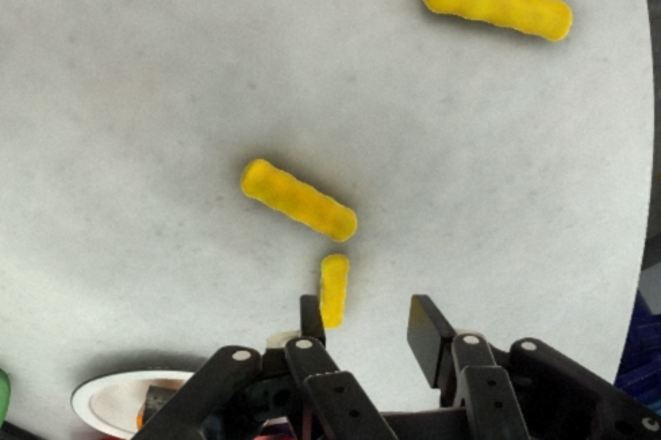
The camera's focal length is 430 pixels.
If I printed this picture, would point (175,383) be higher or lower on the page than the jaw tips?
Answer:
lower
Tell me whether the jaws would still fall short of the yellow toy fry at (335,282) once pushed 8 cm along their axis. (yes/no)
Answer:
no
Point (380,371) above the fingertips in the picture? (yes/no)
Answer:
no
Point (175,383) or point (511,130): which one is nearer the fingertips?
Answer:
point (511,130)
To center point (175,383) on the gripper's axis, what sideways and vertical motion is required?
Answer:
11.3 cm to the left; 10.1 cm down
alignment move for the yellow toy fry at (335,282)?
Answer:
0.7 cm to the left; 0.1 cm up
